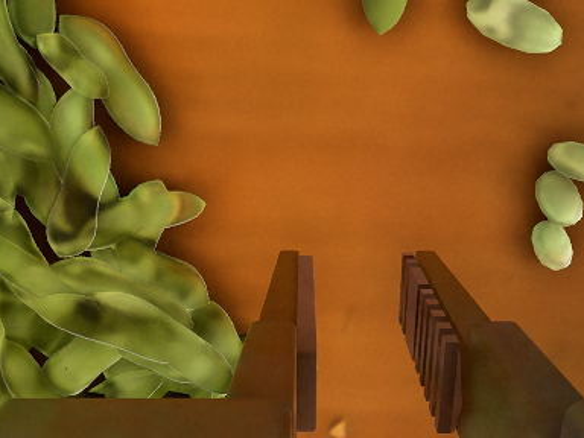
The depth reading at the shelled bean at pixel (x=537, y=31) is 12.7 centimeters.
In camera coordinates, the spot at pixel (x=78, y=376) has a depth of 14.7 centimeters.
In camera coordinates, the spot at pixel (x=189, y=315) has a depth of 15.0 centimeters.
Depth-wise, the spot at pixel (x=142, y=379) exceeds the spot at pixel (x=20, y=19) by 2.6 centimeters.
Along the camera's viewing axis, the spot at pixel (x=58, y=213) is 13.3 centimeters out.
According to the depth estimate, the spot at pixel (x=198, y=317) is 15.2 centimeters from the camera.
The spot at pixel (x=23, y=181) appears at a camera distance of 13.5 centimeters.
